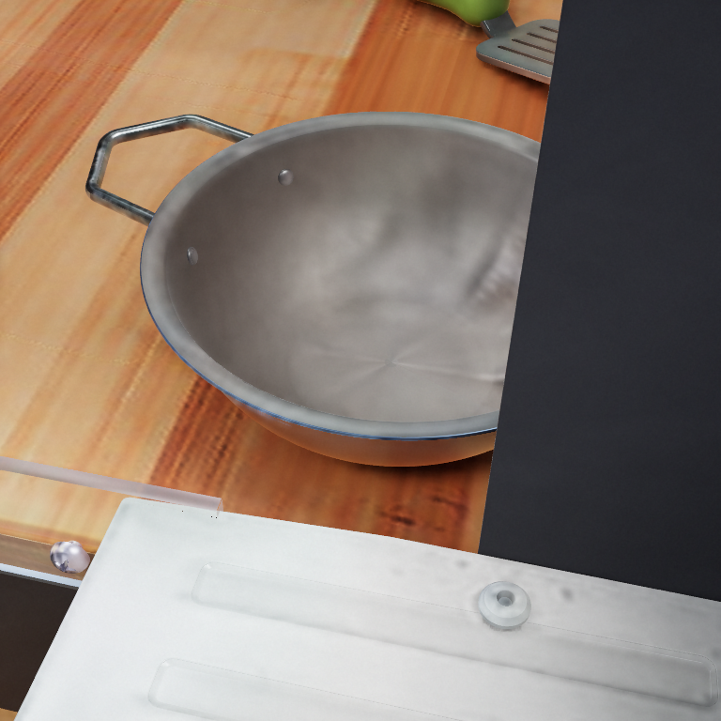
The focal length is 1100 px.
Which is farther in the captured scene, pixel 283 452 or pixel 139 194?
pixel 139 194

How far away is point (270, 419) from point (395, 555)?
0.034 m

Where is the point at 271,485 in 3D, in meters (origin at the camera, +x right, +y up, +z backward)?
(-0.017, -0.024, -0.207)

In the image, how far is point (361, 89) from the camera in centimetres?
31.0

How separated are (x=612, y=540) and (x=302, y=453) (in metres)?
0.071

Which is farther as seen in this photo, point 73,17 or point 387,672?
point 73,17

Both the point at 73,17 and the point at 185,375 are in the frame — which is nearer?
the point at 185,375

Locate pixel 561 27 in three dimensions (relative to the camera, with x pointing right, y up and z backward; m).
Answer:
(0.020, 0.033, -0.110)

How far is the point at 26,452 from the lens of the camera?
0.212 meters

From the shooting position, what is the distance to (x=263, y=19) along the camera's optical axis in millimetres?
339

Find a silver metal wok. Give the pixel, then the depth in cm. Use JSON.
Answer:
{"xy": [278, 252], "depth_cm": 24.2}

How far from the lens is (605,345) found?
0.137 metres

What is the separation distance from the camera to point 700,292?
129mm

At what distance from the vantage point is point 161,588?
0.166 metres

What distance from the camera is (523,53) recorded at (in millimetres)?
317

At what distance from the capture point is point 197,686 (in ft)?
0.510

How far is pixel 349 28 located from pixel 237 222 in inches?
4.96
